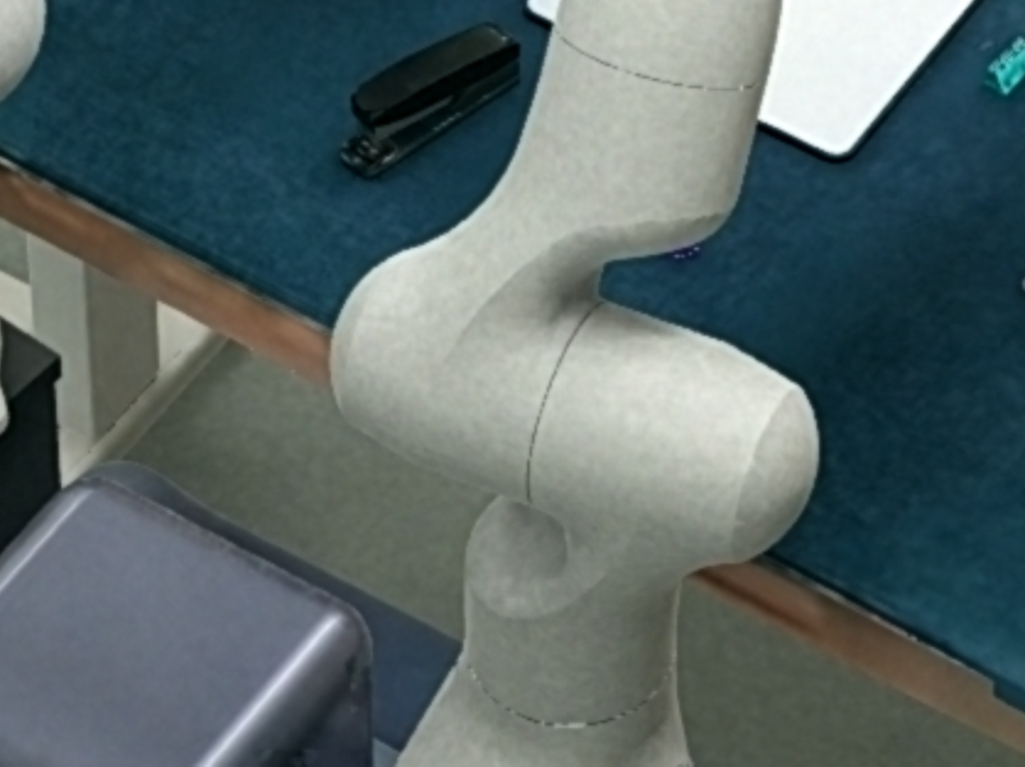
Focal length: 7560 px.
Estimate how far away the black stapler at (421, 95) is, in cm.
440.4
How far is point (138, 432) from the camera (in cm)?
518.2
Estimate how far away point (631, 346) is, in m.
3.766
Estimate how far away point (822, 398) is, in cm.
426.5
